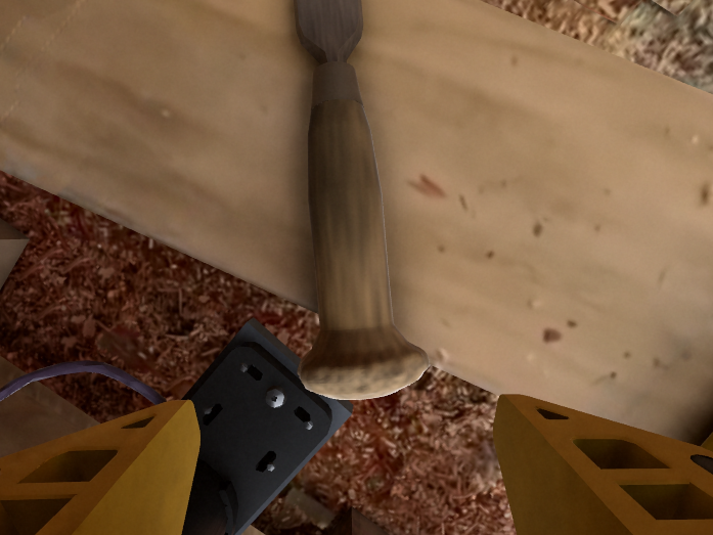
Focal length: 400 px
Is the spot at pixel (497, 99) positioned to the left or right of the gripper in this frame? right
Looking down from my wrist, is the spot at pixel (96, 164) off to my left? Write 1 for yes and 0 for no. 1
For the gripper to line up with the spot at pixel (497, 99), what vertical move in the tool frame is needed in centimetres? up: 5.8
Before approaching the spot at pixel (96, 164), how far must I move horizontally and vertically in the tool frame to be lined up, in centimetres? left: 11.8, then up: 2.9
